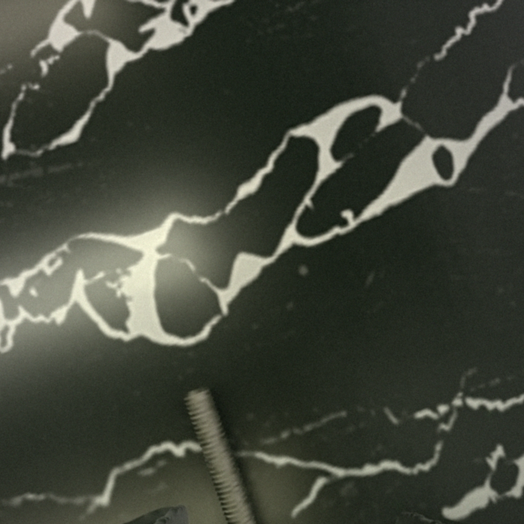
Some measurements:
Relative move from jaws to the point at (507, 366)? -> 48 mm right, 2 mm up and 39 mm forward
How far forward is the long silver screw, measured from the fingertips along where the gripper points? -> 22 mm
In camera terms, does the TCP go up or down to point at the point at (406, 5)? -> up
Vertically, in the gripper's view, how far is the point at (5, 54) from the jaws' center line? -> 63 mm up
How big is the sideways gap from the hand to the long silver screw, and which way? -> 13 mm left
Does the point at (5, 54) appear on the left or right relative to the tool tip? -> left
